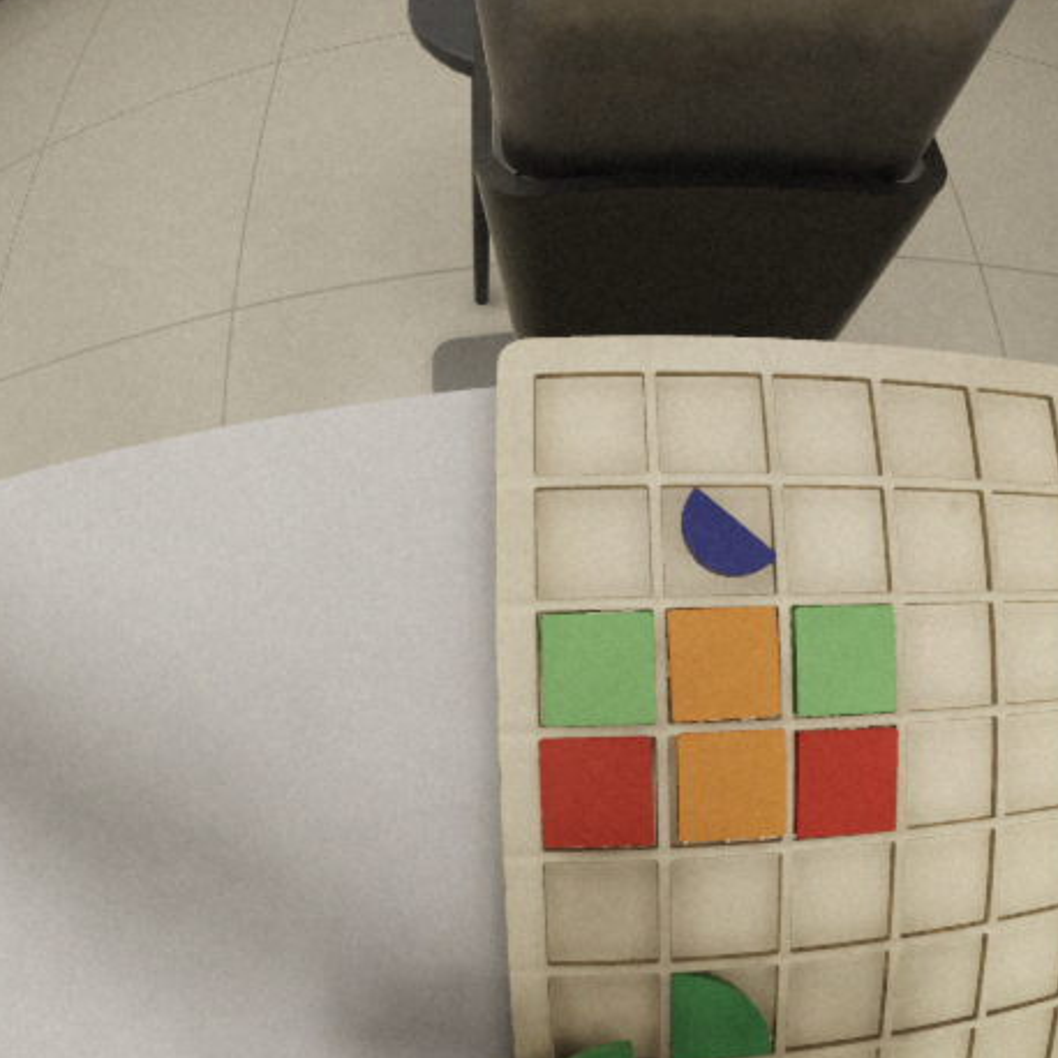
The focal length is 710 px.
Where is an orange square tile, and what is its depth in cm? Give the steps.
Pixel: (724, 652)
Edge pixels: (720, 607), (726, 717)
Apparent size = √((726 − 720)² + (717 − 607)²) = 110 px
Physical size ≈ 2.5 cm
Depth = focal length × physical size ÷ apparent size = 710 × 2.5 ÷ 110 = 16.1 cm
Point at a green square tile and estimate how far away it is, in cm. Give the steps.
Pixel: (615, 657)
Edge pixels: (597, 612), (600, 724)
Apparent size = √((600 − 597)² + (724 − 612)²) = 112 px
Physical size ≈ 2.6 cm
Depth = focal length × physical size ÷ apparent size = 710 × 2.6 ÷ 112 = 16.5 cm
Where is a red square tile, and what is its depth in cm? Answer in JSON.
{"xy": [853, 758], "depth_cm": 16.0}
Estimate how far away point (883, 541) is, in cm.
16.9
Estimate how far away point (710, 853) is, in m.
0.16
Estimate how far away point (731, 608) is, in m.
0.16
